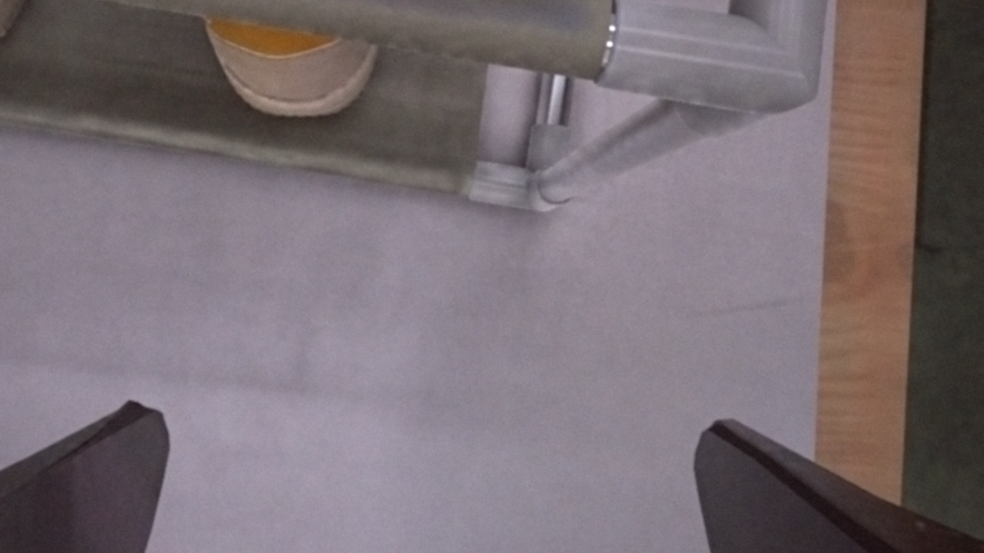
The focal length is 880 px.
end effector tip to the point at [545, 70] distance: 56 millimetres.
the point at [391, 516] depth along approach from fingertips: 76 millimetres.
the point at [391, 516] side relative to gripper (left/right): Left.
